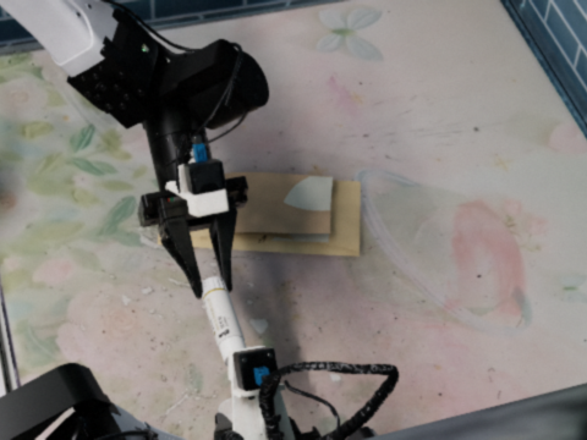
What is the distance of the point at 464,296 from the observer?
4.476 ft

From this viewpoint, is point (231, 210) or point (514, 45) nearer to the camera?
point (231, 210)

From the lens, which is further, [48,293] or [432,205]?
[432,205]

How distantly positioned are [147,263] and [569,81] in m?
0.60

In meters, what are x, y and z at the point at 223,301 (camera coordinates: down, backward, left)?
(0.075, -1.192, 0.065)

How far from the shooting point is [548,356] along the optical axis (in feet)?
4.32

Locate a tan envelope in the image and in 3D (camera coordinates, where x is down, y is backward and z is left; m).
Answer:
[349, 207], at (-0.014, -1.439, -0.062)

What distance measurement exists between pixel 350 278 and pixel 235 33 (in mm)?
417

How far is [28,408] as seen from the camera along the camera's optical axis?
2.454 ft

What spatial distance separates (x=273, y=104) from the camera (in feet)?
5.08

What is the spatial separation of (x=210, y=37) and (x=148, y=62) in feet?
1.40

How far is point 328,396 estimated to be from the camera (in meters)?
1.27

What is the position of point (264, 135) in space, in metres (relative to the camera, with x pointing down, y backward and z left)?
(-0.100, -1.514, 0.034)

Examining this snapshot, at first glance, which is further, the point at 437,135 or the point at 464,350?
the point at 437,135

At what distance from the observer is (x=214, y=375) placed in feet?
4.22

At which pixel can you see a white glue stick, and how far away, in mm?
(213, 304), 1190 mm

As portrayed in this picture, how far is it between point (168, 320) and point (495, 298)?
1.139 ft

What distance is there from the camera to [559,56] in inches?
64.46

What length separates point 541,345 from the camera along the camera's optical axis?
52.17 inches
